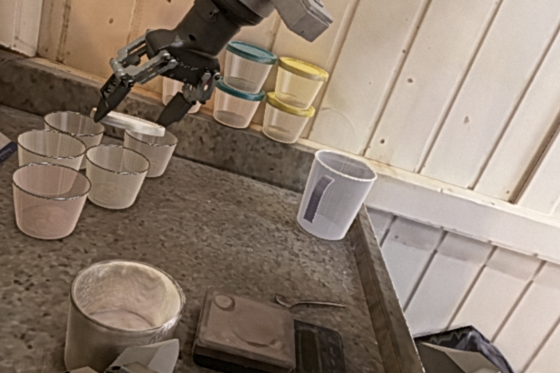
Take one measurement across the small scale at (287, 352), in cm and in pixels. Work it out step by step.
True size ~ 14.3 cm
Opposite edges: (197, 324), (344, 363)
Size in the image = sqrt((344 - 197)**2 + (363 - 324)**2) = 152 px
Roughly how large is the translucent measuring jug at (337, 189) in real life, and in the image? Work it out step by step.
True size ~ 13.1 cm
Opposite edges: (321, 238), (349, 155)
Size in the image = sqrt((349 - 321)**2 + (238 - 155)**2) = 88 px
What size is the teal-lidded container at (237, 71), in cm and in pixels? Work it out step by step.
True size ~ 6.1 cm
Opposite edges: (225, 67), (264, 80)
Size in the image = sqrt((264 - 225)**2 + (80 - 67)**2) = 41 px
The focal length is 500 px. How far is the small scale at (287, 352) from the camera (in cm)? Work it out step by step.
Depth = focal length * true size / size in the image = 500 * 14.3 / 152 = 47.0 cm
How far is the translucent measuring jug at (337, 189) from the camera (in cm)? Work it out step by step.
Depth = focal length * true size / size in the image = 500 * 13.1 / 88 = 74.4 cm
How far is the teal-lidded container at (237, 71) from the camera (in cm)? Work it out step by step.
Depth = focal length * true size / size in the image = 500 * 6.1 / 41 = 74.4 cm
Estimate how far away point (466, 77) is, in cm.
81.1
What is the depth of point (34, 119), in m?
0.765
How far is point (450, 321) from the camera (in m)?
1.019
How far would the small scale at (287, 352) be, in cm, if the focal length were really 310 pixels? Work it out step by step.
Depth = focal length * true size / size in the image = 310 * 14.3 / 152 = 29.2 cm
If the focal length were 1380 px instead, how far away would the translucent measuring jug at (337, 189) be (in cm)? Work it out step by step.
Depth = focal length * true size / size in the image = 1380 * 13.1 / 88 = 205.4 cm
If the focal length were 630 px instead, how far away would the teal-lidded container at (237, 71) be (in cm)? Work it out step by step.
Depth = focal length * true size / size in the image = 630 * 6.1 / 41 = 93.7 cm
